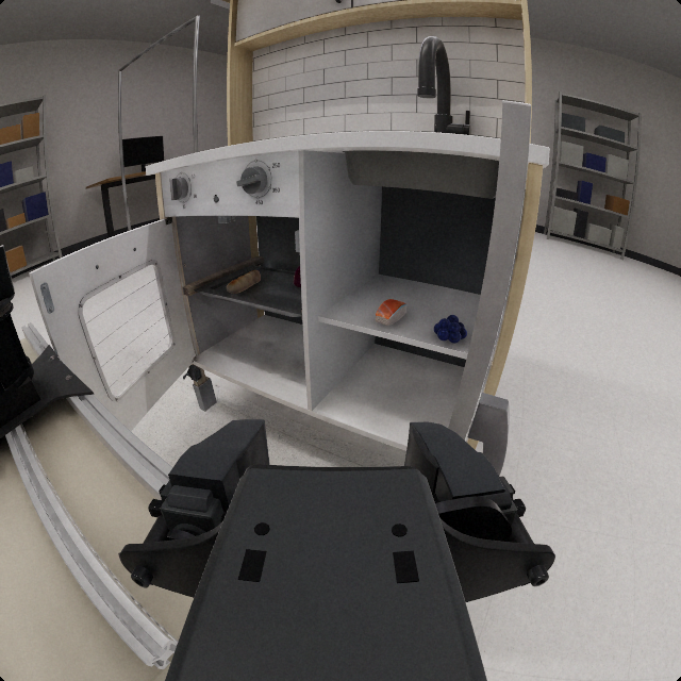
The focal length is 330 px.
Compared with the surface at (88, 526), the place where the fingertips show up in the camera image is higher.
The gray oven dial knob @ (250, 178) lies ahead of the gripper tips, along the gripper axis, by 33.0 centimetres.
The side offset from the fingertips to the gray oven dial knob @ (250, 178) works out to 11.8 centimetres to the left.
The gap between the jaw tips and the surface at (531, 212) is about 29.6 centimetres.
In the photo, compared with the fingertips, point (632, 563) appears lower.
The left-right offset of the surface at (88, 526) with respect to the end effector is 16.9 centimetres to the left.
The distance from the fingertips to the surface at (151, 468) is 15.5 centimetres.
